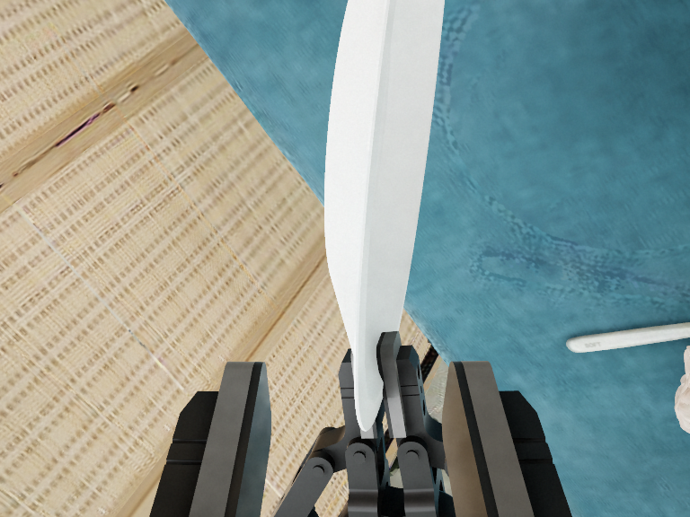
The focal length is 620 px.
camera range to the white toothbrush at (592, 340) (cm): 51.6
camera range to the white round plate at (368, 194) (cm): 12.5
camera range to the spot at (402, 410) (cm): 23.9
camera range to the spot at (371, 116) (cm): 12.0
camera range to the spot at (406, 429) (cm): 24.4
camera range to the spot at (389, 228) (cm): 29.0
